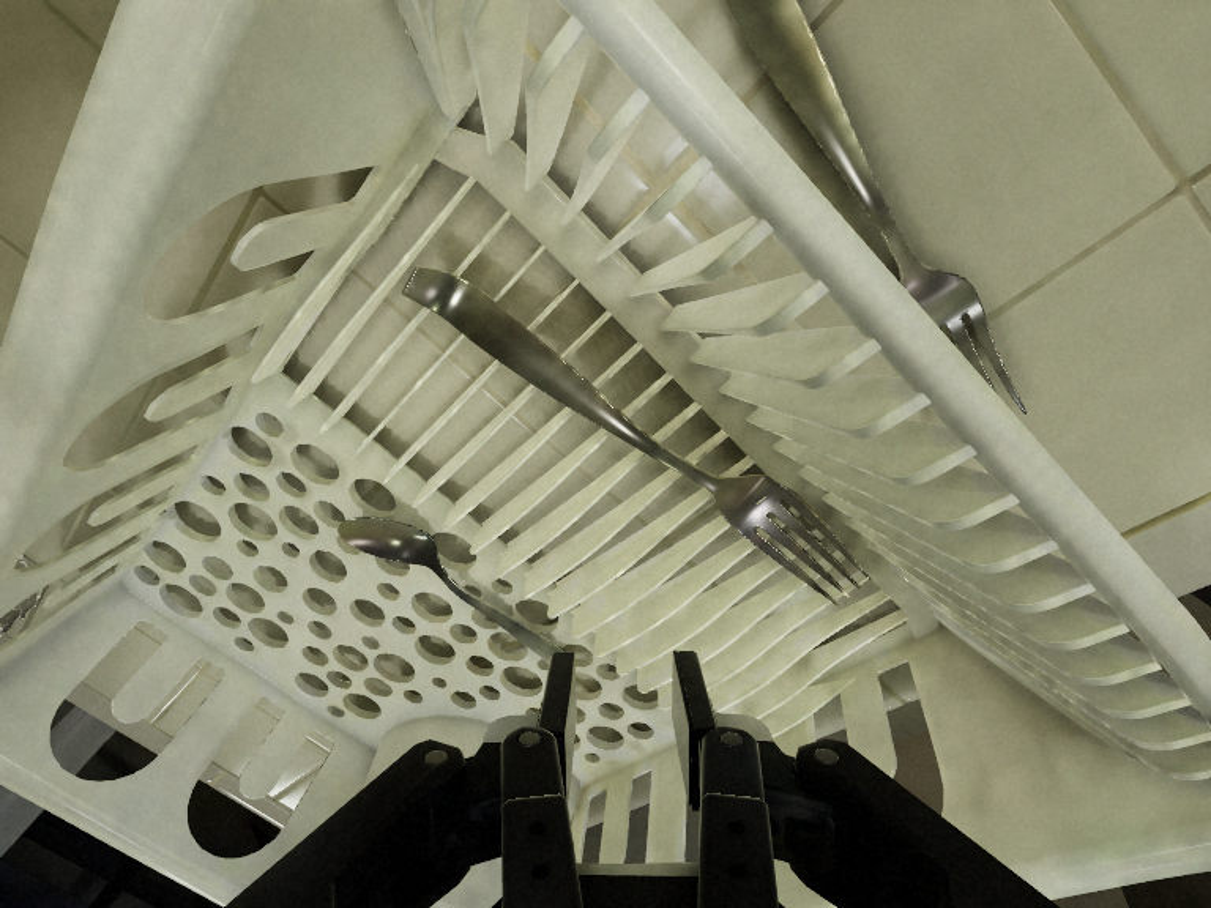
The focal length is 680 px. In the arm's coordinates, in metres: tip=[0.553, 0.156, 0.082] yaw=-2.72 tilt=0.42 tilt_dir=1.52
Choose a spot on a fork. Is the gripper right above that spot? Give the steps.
Fork: pixel (789, 38)
Spot straight below the gripper: (674, 451)
Offset right in the image ≈ 0.026 m
Offset up in the image ≈ 0.151 m
Image right, in the arm's axes = (cos(yaw), sin(yaw)) = (cos(-2.72), sin(-2.72)) = (-0.912, -0.409)
Image up, in the arm's axes = (-sin(yaw), cos(yaw)) = (0.409, -0.912)
Move = offset right × image right + offset up × image up = 0.026 × (-0.912, -0.409) + 0.151 × (0.409, -0.912) = (0.038, -0.148) m
Target = tip + move = (0.553, 0.156) + (0.038, -0.148) = (0.591, 0.008) m
Distance to move = √(0.038² + (-0.148)²) = 0.153 m
Lined up (within 0.02 m)? 0.153 ≥ 0.02, so no
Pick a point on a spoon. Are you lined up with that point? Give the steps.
Spoon: pixel (398, 543)
Spot straight below the gripper: (674, 451)
Offset right in the image ≈ -0.128 m
Offset up in the image ≈ -0.056 m
Image right, in the arm's axes = (cos(yaw), sin(yaw)) = (cos(-2.72), sin(-2.72)) = (-0.912, -0.409)
Image up, in the arm's axes = (-sin(yaw), cos(yaw)) = (0.409, -0.912)
Move = offset right × image right + offset up × image up = -0.128 × (-0.912, -0.409) + (-0.056) × (0.409, -0.912) = (0.094, 0.103) m
Target = tip + move = (0.553, 0.156) + (0.094, 0.103) = (0.647, 0.259) m
Distance to move = √(0.094² + 0.103²) = 0.139 m
Lined up (within 0.02 m)? 0.139 ≥ 0.02, so no
